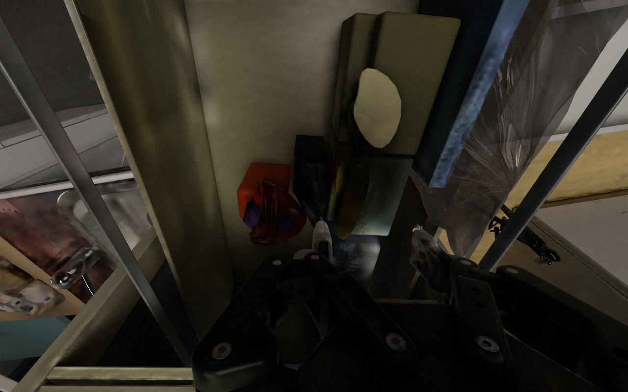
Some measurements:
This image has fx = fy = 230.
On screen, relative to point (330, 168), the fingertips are lower.
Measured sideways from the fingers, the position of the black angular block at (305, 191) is 2.2 in left.
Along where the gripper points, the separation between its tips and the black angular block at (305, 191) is 5.3 in.
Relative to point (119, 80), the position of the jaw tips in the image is lower.
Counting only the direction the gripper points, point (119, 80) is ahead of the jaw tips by 1.5 in.
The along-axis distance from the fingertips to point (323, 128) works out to 8.8 in.
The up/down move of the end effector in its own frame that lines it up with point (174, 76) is 5.4 in up.
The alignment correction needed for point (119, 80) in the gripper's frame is 8.0 in left and 4.5 in up.
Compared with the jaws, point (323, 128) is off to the left.
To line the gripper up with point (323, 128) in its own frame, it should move 1.3 in left and 3.2 in up.
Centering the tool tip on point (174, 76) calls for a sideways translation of 8.2 in left.
